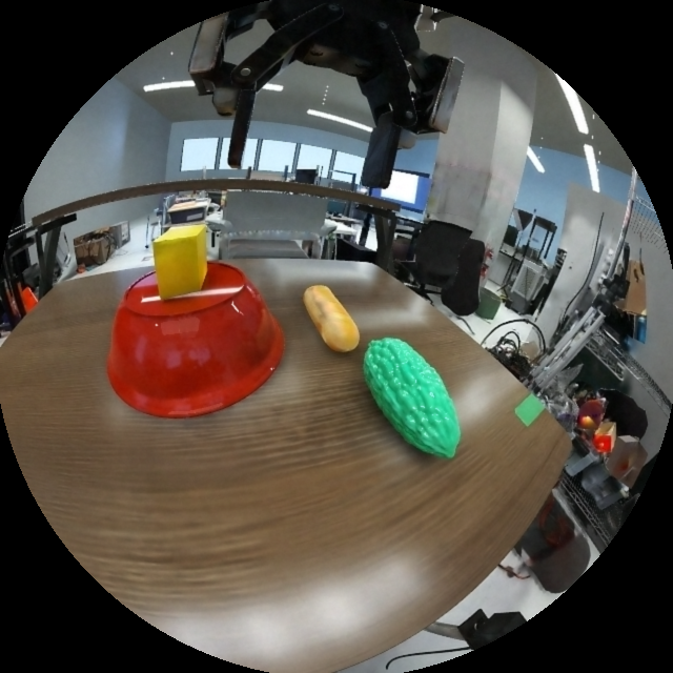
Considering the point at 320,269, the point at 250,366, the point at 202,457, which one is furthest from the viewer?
the point at 320,269

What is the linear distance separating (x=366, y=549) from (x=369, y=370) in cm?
10.4

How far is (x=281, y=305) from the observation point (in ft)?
0.81

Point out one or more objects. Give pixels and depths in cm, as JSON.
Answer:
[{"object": "red bowl", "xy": [191, 368], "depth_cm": 11.6}, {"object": "yellow block", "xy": [189, 247], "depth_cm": 11.6}, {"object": "green bumpy oval toy", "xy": [392, 385], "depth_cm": 13.0}, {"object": "yellow bread roll", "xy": [331, 315], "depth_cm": 20.3}]

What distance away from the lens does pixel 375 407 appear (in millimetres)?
156

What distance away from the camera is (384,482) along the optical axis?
4.35 inches

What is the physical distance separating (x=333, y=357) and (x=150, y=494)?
0.534 ft

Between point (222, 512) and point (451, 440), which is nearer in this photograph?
point (222, 512)

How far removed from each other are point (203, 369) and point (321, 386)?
0.263ft

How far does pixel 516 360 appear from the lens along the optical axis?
109.1cm

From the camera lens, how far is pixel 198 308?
120mm

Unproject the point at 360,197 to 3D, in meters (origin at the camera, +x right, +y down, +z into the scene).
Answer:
(0.036, -0.212, 0.316)

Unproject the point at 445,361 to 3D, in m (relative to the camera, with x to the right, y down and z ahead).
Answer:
(0.109, 0.025, 0.218)

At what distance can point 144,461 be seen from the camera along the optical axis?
8.5 centimetres

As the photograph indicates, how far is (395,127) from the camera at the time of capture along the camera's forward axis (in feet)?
0.27

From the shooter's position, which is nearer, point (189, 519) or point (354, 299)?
point (189, 519)

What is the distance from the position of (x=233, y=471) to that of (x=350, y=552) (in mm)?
70

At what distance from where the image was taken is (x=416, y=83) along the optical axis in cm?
7.9
